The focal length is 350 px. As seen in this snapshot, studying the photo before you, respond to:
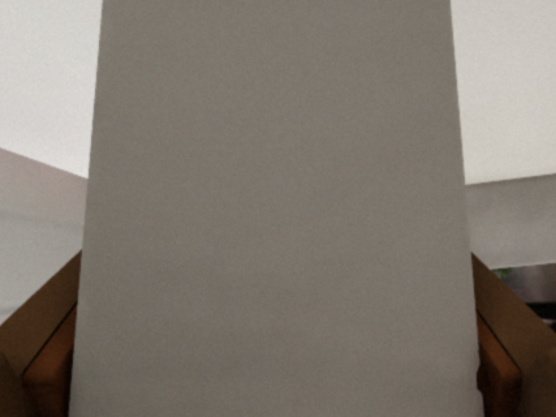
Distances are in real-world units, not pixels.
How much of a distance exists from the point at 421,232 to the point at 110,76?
0.040m

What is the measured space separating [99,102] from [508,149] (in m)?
0.504

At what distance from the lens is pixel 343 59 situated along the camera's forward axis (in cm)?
4.2

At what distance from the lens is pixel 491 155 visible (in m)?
0.453

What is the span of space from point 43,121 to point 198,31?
11.11 inches

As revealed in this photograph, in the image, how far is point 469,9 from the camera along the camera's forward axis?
186 millimetres

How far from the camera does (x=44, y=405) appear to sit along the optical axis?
3.5 centimetres

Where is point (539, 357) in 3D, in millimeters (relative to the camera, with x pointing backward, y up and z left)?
(-31, -14, -24)

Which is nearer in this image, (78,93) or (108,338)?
(108,338)

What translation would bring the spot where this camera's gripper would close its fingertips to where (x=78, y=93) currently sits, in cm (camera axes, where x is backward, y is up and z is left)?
(-16.4, 8.3, 13.2)

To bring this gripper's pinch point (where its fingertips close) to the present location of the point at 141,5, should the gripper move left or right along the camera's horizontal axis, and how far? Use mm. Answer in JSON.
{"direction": "left", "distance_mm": 16}

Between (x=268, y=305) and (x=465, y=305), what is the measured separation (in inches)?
0.85

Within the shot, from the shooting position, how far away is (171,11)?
1.66 inches

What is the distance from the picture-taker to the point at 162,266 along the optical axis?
3.8cm

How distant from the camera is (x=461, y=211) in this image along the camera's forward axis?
39mm

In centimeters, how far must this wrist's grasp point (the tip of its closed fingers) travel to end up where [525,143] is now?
47.0

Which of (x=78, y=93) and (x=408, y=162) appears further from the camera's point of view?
(x=78, y=93)

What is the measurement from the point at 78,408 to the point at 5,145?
345mm

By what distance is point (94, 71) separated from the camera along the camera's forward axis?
0.688ft

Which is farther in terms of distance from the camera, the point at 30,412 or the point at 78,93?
the point at 78,93

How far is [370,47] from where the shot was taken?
4.2 centimetres

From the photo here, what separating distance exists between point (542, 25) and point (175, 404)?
270 mm

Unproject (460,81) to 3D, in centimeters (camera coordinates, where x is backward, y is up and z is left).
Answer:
(-26.0, 9.5, -13.7)

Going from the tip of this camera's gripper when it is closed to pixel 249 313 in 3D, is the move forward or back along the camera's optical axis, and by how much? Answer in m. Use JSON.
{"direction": "back", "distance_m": 0.030}

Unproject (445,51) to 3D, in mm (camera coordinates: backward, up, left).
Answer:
(-42, 19, -21)
